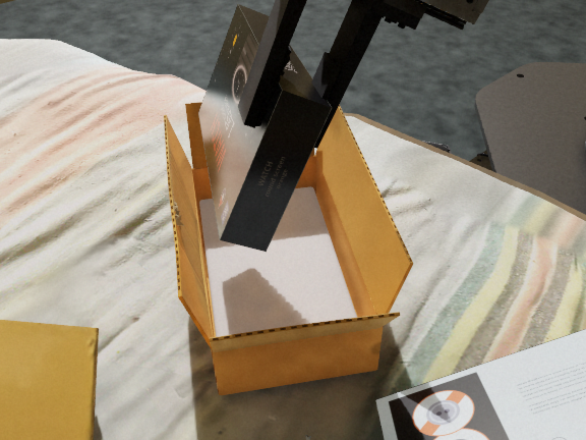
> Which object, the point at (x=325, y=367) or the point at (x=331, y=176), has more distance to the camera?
The point at (x=331, y=176)
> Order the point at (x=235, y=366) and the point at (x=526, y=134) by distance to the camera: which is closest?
The point at (x=235, y=366)
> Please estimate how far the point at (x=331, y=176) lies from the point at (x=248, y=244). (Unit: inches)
Roughly 7.4 in
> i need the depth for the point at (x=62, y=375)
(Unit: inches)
Roughly 15.8 in
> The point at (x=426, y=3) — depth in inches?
Roughly 12.7 in
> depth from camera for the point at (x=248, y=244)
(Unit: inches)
Roughly 14.3 in
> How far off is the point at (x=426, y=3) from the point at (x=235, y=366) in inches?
Roughly 10.3 in
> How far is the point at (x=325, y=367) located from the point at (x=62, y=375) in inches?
Roughly 7.0 in
